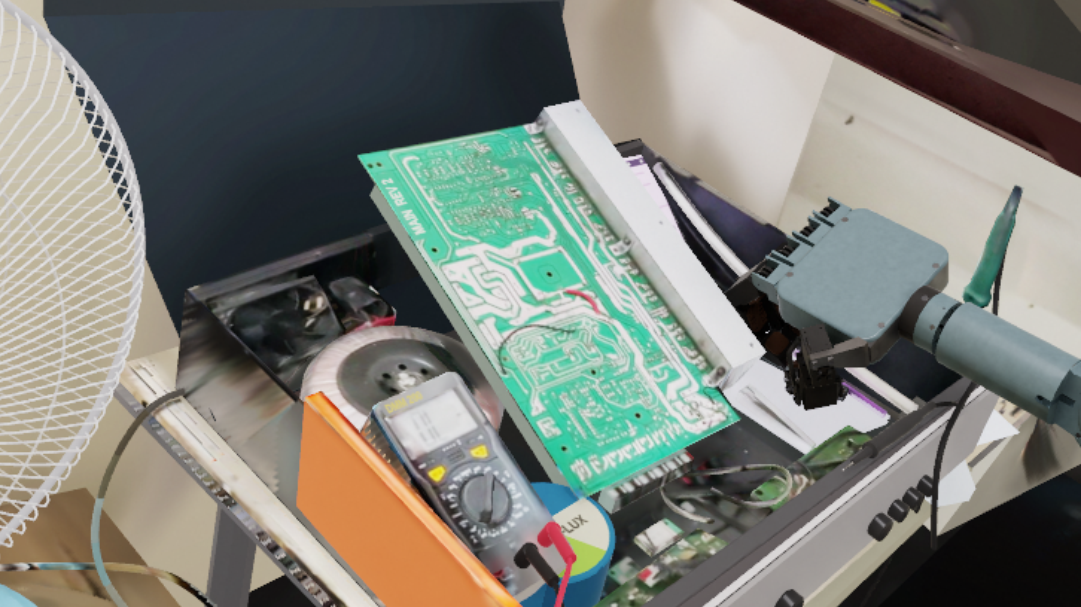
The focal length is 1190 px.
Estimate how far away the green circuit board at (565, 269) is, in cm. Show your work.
True span: about 30.2 cm
Opposite edges: (478, 132), (691, 467)
Apparent span = sqrt((691 - 478)^2 + (467 - 132)^2) = 397 px
Depth = focal length * true span / apparent span = 1190 * 30.2 / 397 = 90.5 cm
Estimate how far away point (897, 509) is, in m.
0.833
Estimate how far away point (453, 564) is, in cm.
63.5
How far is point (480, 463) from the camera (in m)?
0.695
